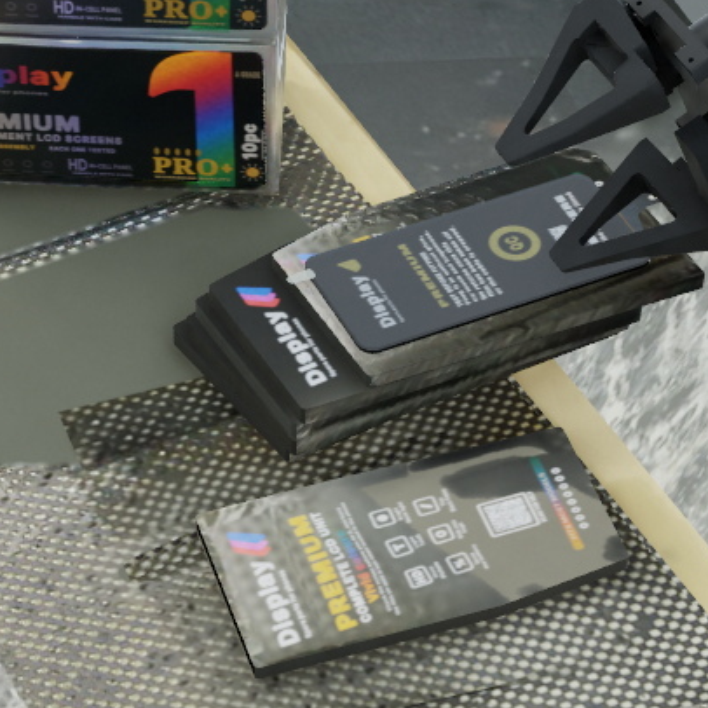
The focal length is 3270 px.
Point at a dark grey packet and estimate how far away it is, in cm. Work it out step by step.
Position in the image: (524, 551)
Endpoints: (222, 598), (601, 500)
Size in pixels = sqrt((601 - 222)^2 + (598 - 500)^2) = 391 px
Physical size ≈ 18.7 cm
Distance = focal length * physical size / size in pixels = 3270 * 18.7 / 391 = 156.4 cm
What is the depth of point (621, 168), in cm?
156.4
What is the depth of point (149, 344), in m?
1.615
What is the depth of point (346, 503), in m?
1.532
